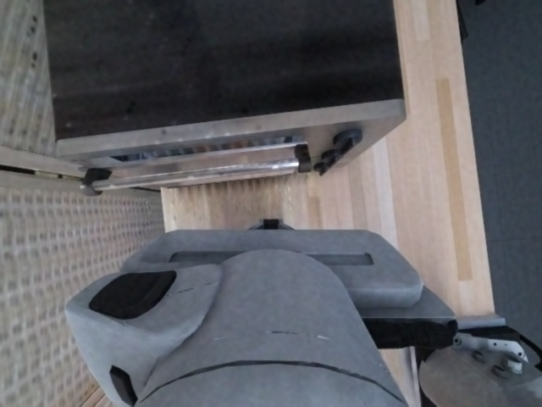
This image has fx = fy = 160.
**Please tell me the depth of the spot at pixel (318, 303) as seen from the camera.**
5.5 cm

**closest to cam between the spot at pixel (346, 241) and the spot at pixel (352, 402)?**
the spot at pixel (352, 402)

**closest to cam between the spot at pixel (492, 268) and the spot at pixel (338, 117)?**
the spot at pixel (338, 117)

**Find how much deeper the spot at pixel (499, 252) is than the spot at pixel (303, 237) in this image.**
99.7 cm

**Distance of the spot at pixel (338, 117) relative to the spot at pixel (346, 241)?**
13.5 cm

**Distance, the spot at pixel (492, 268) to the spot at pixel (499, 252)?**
12.1 cm

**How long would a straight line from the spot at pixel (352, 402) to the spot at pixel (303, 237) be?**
10.9 cm

